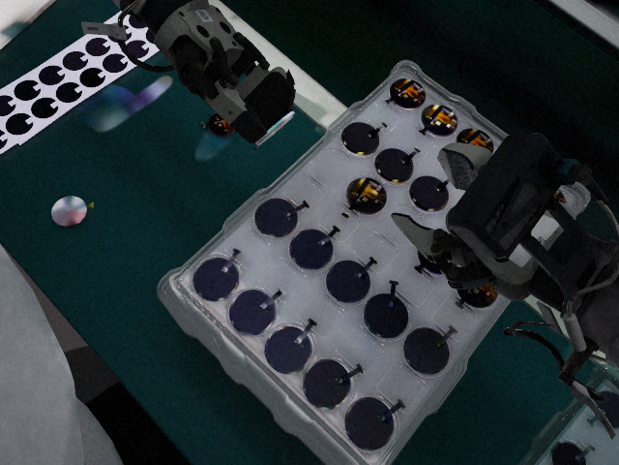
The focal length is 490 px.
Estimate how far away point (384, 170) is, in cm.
55.6
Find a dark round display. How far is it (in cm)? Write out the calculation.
Location: (309, 252)
Opposite edges: (293, 237), (332, 251)
Size in the image = √((332 - 293)² + (251 - 237)²) = 41 px
True size ≈ 4.4 cm
Depth = focal length · true size / size in the image = 490 · 4.4 / 41 = 52.6 cm
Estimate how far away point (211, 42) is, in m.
0.414
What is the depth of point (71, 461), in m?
0.146
